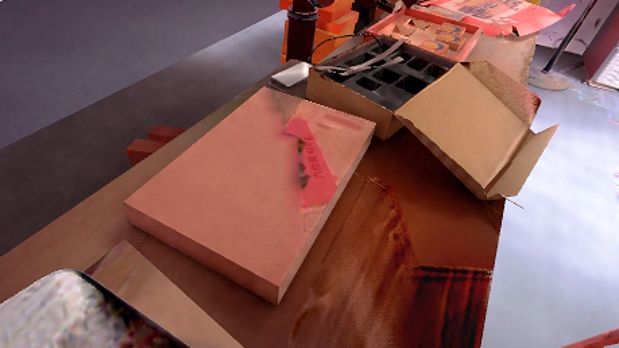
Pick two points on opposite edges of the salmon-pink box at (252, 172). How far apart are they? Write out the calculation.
Physical span ≈ 31.2 cm
Edge pixels: (196, 141), (329, 216)
Span in the image = sqrt((329 - 196)^2 + (216 - 141)^2) = 153 px
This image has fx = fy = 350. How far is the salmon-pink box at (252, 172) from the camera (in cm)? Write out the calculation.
Distance = focal length * physical span / span in the image = 350 * 31.2 / 153 = 71.4 cm
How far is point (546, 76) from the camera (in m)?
2.707
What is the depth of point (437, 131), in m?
0.815
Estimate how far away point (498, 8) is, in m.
1.580
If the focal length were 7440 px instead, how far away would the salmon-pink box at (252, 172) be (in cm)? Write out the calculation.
Distance = focal length * physical span / span in the image = 7440 * 31.2 / 153 = 1517.2 cm
